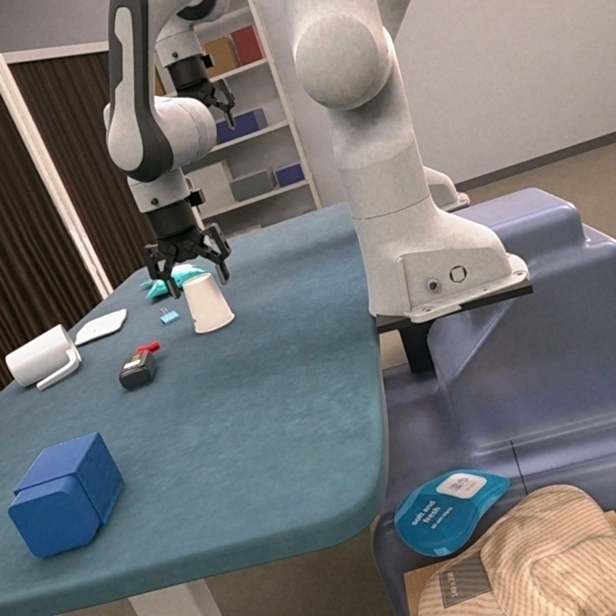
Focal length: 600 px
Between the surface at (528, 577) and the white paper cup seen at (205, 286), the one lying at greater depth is the white paper cup seen at (205, 286).
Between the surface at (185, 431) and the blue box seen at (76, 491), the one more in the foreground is the blue box seen at (76, 491).
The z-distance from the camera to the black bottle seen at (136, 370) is 90.0 cm.
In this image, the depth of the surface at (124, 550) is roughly 53.7 cm.
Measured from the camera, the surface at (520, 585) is 74.0 cm away.
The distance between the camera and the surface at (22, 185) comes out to 182.4 cm.
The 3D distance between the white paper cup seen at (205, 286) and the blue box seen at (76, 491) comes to 52.2 cm.
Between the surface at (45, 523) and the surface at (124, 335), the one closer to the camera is the surface at (45, 523).
